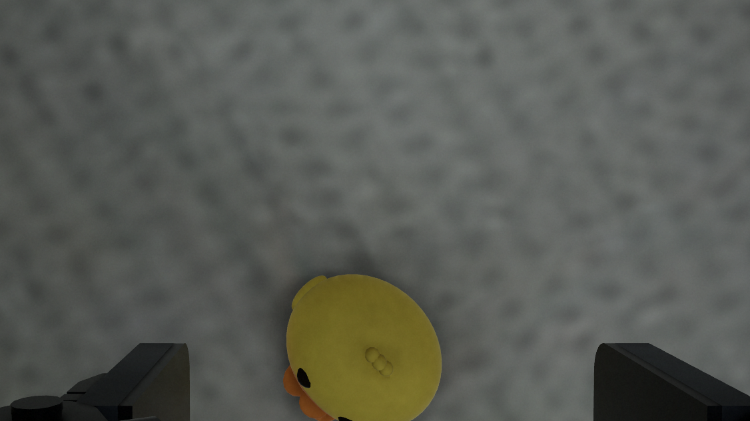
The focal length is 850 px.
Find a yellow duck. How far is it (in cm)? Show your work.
Pixel: (342, 340)
Endpoints: (286, 346), (441, 357)
Apparent size = √((441 − 286)² + (357 − 346)²) = 155 px
Real size ≈ 3.1 cm
Distance = focal length × real size / apparent size = 850 × 3.1 / 155 = 17.0 cm
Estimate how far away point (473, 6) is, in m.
0.194
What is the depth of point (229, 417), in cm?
19.9
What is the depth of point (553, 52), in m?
0.195
